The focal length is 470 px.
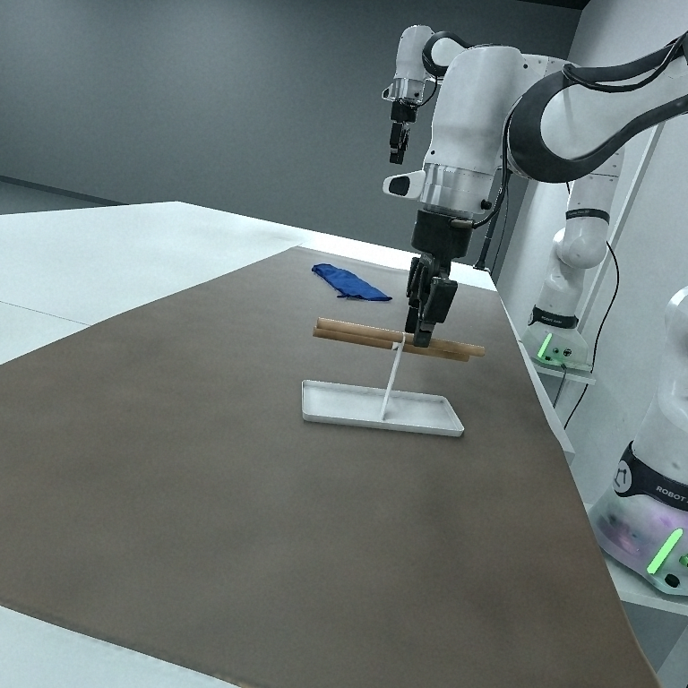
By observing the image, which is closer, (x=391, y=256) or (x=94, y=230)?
(x=94, y=230)

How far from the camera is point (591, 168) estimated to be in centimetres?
45.4

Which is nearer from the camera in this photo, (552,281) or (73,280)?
(73,280)

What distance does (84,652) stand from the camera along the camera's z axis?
0.33m

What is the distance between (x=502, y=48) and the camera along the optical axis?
1.639ft

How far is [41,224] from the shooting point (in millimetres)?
1429

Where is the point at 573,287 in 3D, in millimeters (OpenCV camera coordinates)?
(658, -163, 1340)

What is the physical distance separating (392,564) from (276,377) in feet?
1.27

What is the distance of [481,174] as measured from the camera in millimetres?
543

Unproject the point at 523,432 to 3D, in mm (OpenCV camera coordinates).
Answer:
(284, 140, 740)

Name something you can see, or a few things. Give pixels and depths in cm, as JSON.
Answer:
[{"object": "white stand", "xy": [409, 410], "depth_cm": 73.3}, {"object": "blue towel", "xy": [345, 281], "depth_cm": 144.1}]

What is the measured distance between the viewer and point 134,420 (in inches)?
23.21

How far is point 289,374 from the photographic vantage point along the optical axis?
0.78m

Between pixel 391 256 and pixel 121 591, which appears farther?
pixel 391 256

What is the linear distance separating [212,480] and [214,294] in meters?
0.67

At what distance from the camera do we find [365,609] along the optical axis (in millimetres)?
398

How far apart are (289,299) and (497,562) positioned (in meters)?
0.83

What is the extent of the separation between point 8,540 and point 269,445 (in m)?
0.27
